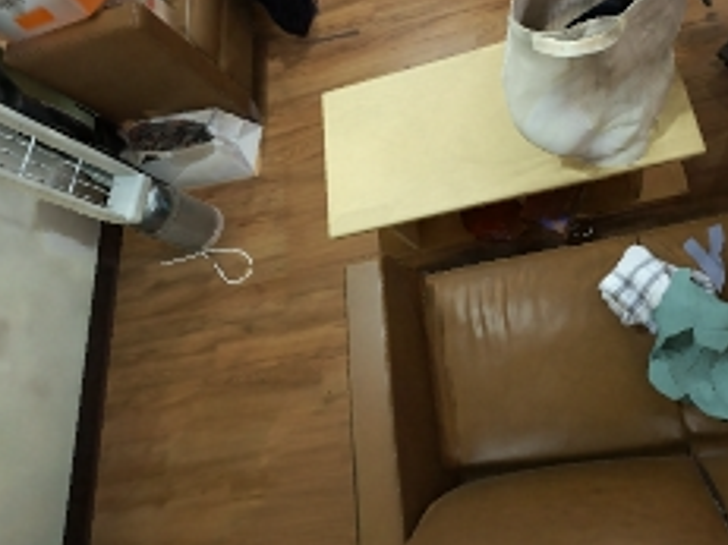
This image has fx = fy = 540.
> Of the two, the tower fan at column 140, row 193 and the couch at column 619, row 524, which is closest to the camera? Reply in plain English.
The couch, it seems.
> How far does the camera sit from the teal cloth at column 710, row 338, in feet? Reply in plain English.
The teal cloth at column 710, row 338 sits about 3.2ft away.
> Compute the depth of the spot at pixel column 215, row 26 in camera coordinates. (Unit: feet) Reply in plain English.
7.2ft, roughly.
> I'd like to know how much farther the spot at pixel column 178, row 231 is than the spot at pixel column 568, row 193 from where the camera is. (Unit: feet) Reply in plain English.
About 2.2ft.
> Looking at this photo, would you say the spot at pixel column 253, row 294 is nearer to the camera than the spot at pixel column 679, row 149? True or false?
false
